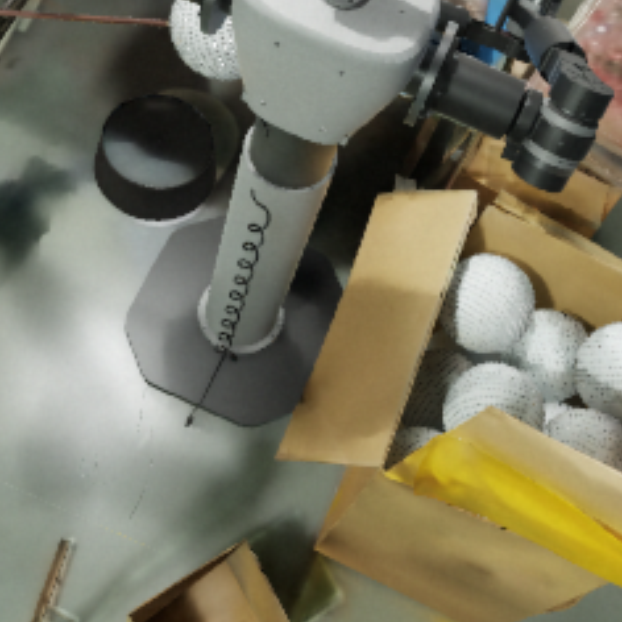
Would a ruler show the dark cylinder as wider than 0.17 metres?
=> Yes
At what distance from the camera does the dark cylinder appear? Answer in metres.
=> Approx. 2.74 metres
